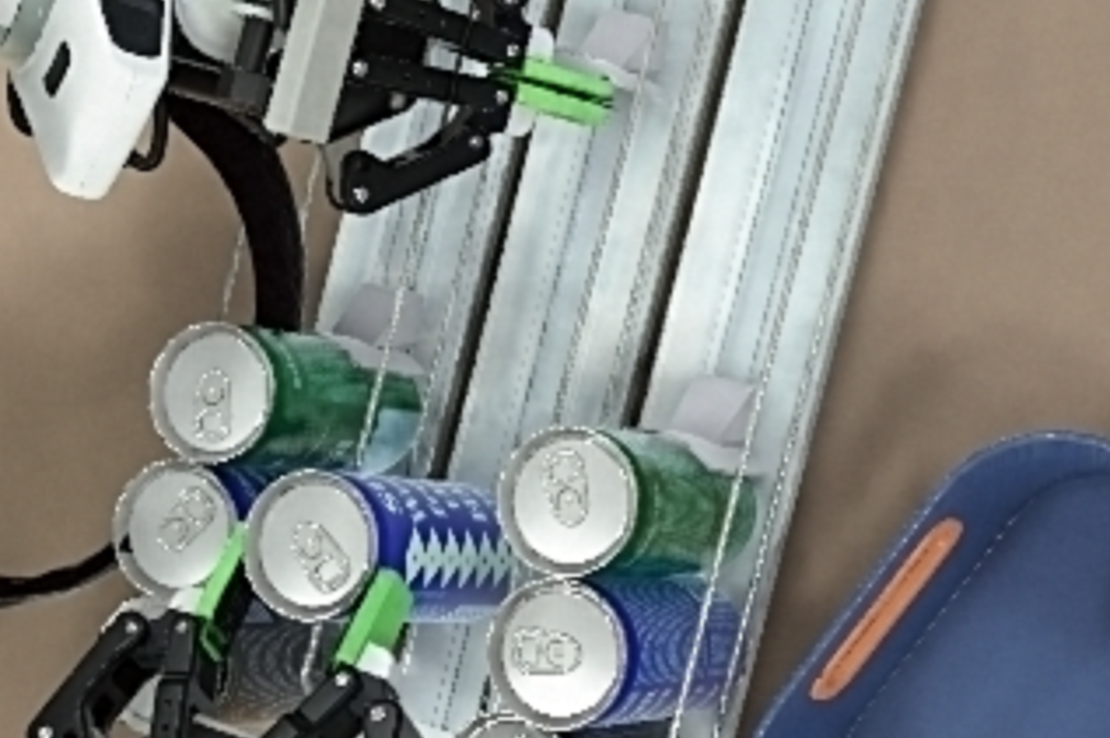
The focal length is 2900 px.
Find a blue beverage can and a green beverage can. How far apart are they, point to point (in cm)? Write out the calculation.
Blue beverage can: pixel (611, 652), depth ~ 99.0 cm
Green beverage can: pixel (544, 501), depth ~ 100.4 cm
Difference across the image ~ 5.5 cm
Depth difference = 100.4 - 99.0 = 1.4 cm
Distance = sqrt(difference across the image**2 + depth difference**2) = sqrt(5.5**2 + 1.4**2) = 5.7 cm
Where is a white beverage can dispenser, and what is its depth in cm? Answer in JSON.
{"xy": [562, 274], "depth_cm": 115.2}
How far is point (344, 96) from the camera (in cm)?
105.1
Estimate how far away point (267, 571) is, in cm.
101.3
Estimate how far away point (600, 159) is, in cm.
114.6
